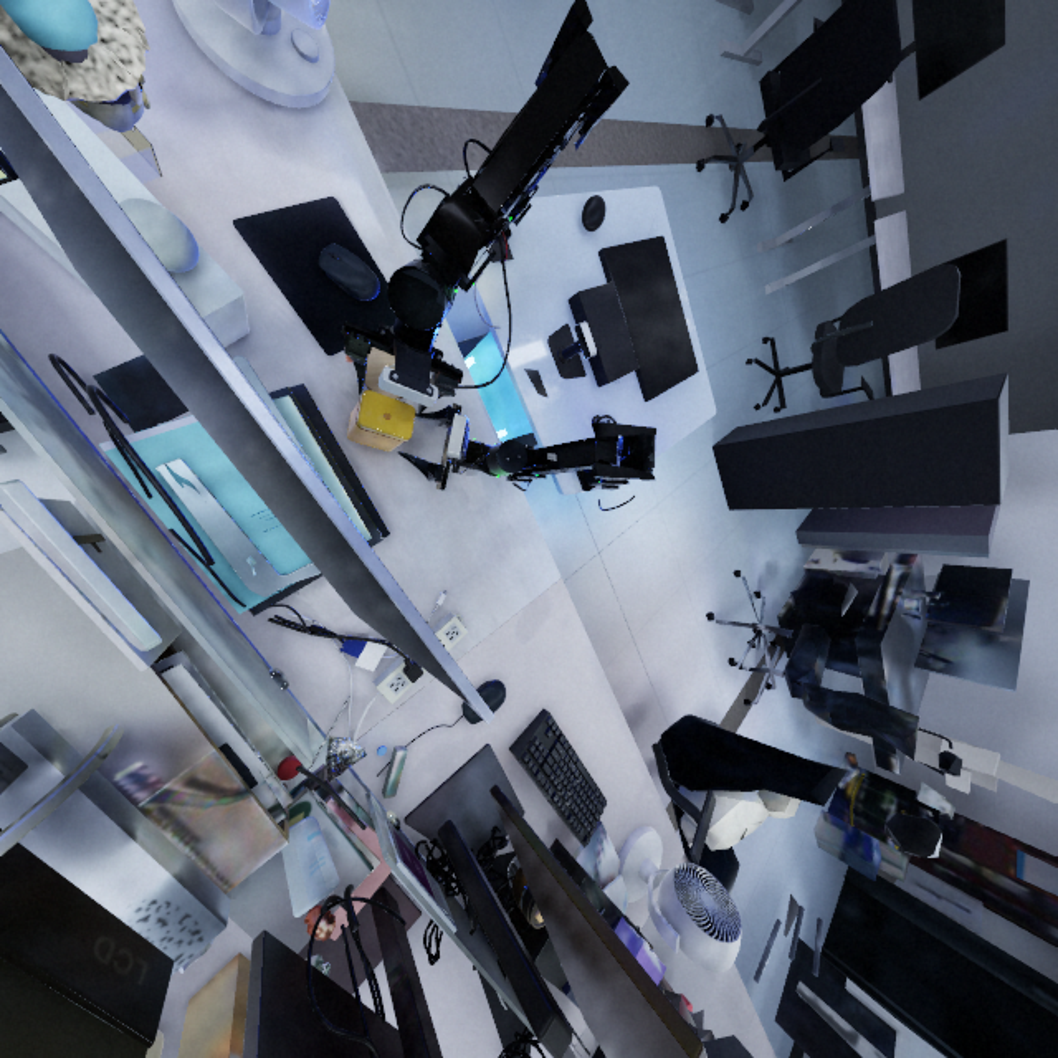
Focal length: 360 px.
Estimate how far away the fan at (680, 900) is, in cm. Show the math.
Real span ≈ 21.0 cm
Edge pixels: (654, 926), (709, 872)
Span in the image = √((709 − 654)² + (926 − 872)²) = 77 px
Depth = focal length × real span / span in the image = 360 × 21.0 / 77 = 98.2 cm
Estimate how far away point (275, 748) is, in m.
0.605
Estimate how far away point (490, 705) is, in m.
0.790
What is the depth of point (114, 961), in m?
0.331
